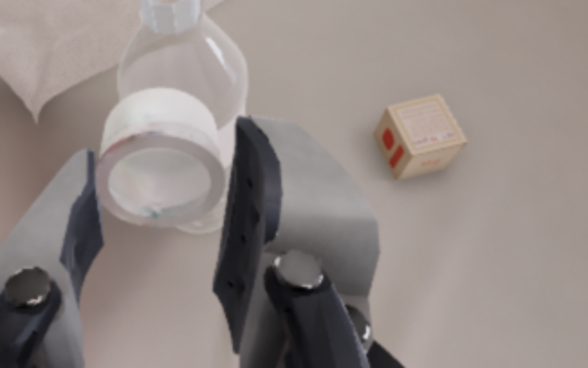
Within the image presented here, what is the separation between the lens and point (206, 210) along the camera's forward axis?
127 mm

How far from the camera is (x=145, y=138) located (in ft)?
0.349

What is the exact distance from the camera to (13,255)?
8.8 cm

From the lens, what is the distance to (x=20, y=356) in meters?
0.069

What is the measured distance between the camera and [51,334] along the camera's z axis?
0.079 meters

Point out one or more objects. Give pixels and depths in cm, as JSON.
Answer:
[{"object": "off-white textured sheet", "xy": [51, 26], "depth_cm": 45.8}, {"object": "small tan cube box", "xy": [422, 150], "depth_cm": 40.2}]

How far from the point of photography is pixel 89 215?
104 millimetres

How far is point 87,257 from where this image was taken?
4.30 inches
